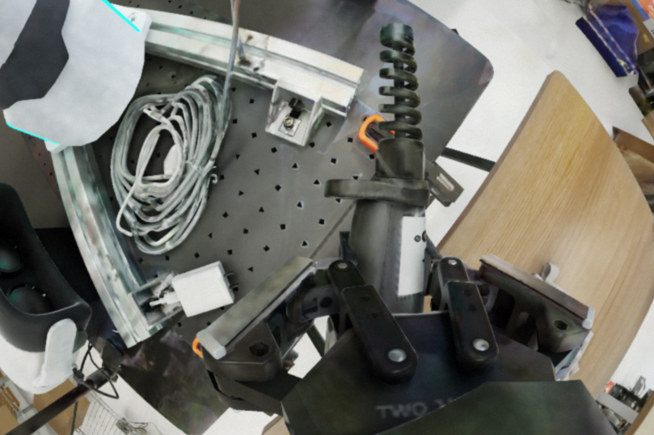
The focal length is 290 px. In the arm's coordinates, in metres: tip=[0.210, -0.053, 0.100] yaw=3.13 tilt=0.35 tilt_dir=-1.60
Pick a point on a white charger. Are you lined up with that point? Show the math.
White charger: pixel (208, 286)
Where the gripper would land: (360, 233)
Offset right in the image ≈ -0.134 m
Offset up in the image ≈ -0.047 m
Image right, in the arm's axes = (cos(yaw), sin(yaw)) = (cos(3.13), sin(3.13)) = (-1.000, 0.012)
Image up, in the arm's axes = (-sin(yaw), cos(yaw)) = (-0.012, -1.000)
Move = offset right * image right + offset up * image up = -0.134 * (-1.000, 0.012) + (-0.047) * (-0.012, -1.000) = (0.135, 0.045) m
Target = tip + move = (0.210, -0.053) + (0.135, 0.045) = (0.345, -0.008) m
Length of the move = sqrt(0.135^2 + 0.045^2) = 0.142 m
Lined up (within 0.02 m)? 0.142 >= 0.02, so no
